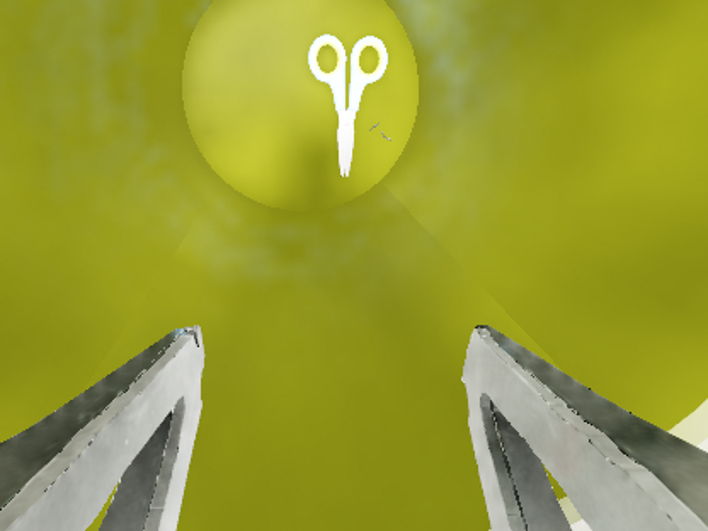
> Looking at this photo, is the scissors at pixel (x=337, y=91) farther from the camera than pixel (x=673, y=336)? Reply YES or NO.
YES
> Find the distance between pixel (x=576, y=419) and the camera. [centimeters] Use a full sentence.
The distance between the lens and pixel (x=576, y=419) is 5.7 centimeters.
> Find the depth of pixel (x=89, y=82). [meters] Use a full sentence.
The camera is separated from pixel (x=89, y=82) by 0.191 meters.
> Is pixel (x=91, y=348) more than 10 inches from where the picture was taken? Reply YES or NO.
NO
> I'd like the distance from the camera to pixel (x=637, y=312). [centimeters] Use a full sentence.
Pixel (x=637, y=312) is at a depth of 16.7 centimeters.
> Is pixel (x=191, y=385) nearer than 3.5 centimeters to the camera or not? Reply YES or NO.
NO
